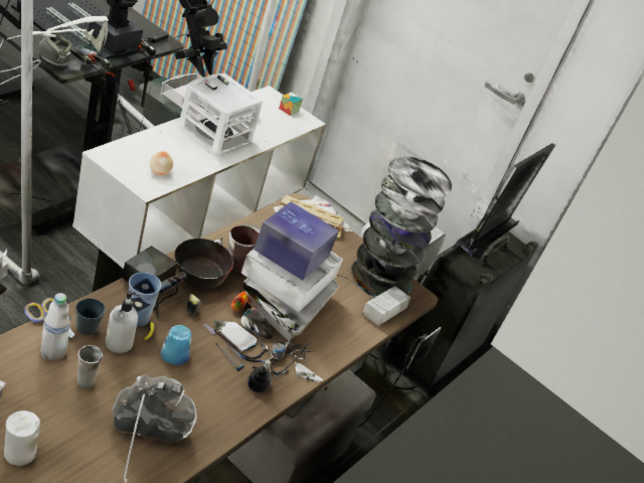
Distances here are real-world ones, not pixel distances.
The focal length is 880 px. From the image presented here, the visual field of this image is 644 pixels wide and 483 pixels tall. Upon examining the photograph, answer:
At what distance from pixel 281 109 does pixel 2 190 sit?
130.2cm

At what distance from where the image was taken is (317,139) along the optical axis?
3.387 meters

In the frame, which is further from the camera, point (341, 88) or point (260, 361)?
point (341, 88)

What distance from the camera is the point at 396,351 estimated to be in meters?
3.567

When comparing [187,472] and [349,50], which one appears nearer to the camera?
[187,472]

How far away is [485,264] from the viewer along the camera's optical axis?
10.932ft

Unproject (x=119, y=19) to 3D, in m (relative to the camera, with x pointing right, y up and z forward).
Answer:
(-0.756, 0.827, 3.302)

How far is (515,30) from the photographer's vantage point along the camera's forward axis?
3416mm

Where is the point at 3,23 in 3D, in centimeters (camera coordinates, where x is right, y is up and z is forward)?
(-118.0, 80.8, 329.4)

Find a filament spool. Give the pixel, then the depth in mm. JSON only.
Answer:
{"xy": [390, 210], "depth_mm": 2676}

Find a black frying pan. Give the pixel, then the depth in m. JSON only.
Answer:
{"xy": [202, 267], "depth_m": 2.659}

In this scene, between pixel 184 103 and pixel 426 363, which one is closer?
pixel 184 103

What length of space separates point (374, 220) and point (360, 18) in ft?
4.789

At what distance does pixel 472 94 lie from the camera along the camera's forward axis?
3.641m

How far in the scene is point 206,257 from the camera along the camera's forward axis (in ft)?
8.825

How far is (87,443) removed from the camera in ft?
6.866

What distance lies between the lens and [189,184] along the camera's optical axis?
283.9 cm

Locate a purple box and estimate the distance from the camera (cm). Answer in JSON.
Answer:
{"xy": [313, 239], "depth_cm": 250.4}

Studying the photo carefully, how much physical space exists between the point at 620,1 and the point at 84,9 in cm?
203.4

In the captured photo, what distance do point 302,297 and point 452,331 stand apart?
1038 millimetres
